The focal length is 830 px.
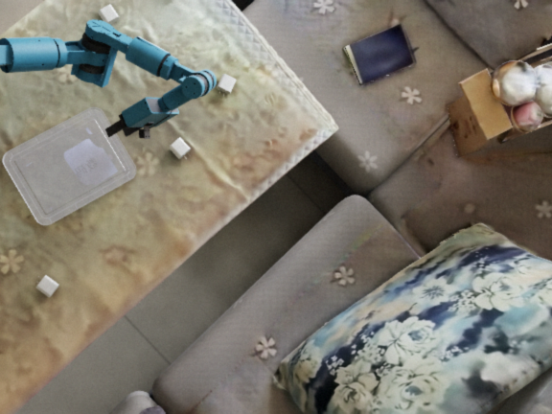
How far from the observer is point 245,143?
2365 millimetres

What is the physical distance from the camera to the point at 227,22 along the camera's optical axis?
7.930ft

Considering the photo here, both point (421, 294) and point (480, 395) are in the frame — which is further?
point (421, 294)

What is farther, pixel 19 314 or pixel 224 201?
pixel 224 201

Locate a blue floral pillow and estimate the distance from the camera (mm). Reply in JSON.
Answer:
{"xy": [403, 333], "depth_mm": 2411}

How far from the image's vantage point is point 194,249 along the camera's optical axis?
2289mm

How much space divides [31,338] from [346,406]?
2.942ft

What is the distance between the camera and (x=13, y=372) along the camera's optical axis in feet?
7.07

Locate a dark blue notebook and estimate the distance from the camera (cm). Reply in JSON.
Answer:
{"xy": [384, 56], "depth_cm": 282.6}

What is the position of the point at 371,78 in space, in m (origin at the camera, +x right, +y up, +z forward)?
(0.321, 0.434, 2.805)

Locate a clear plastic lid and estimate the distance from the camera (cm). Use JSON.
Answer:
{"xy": [71, 159], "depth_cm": 226.7}

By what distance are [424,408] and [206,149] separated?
3.040 feet

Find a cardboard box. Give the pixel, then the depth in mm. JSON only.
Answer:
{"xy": [504, 103], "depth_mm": 2526}

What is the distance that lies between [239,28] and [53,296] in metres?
0.93

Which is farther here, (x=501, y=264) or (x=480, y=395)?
(x=501, y=264)

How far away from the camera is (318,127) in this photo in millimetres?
2411

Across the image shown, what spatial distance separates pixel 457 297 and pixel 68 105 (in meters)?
1.25

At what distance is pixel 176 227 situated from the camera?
229.1 centimetres

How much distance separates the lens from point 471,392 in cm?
224.6

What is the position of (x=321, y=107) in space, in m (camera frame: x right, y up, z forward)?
(0.132, 0.289, 2.423)

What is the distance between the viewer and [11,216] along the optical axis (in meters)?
2.22
